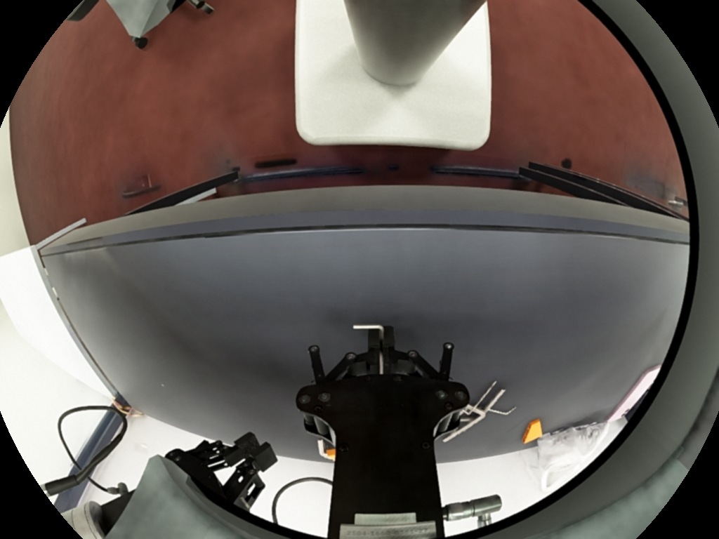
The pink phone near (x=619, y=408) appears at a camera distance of 27.5cm.
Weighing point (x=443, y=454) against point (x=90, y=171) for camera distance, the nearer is point (x=443, y=454).
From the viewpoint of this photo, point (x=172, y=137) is 79.7cm away.
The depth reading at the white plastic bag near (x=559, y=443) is 27.7cm.
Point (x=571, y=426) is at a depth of 30.1cm.
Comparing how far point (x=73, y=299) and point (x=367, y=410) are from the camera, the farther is point (x=73, y=299).
